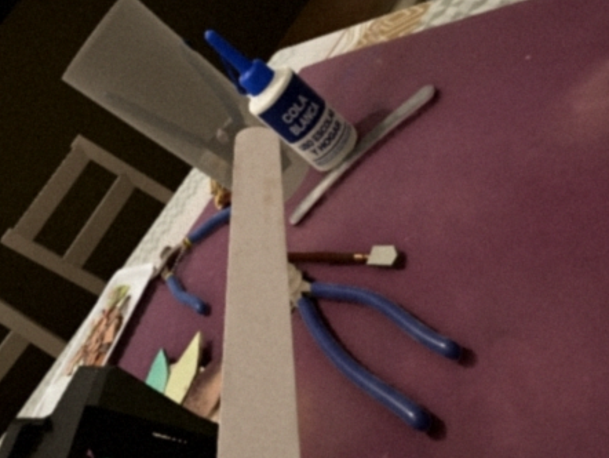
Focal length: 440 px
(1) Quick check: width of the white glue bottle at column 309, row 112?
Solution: 5.3 centimetres
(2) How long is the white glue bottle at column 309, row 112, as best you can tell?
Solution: 10.1 centimetres
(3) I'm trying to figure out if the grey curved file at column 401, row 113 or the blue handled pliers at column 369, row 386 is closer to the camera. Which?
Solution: the blue handled pliers
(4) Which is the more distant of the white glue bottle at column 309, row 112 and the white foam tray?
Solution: the white foam tray
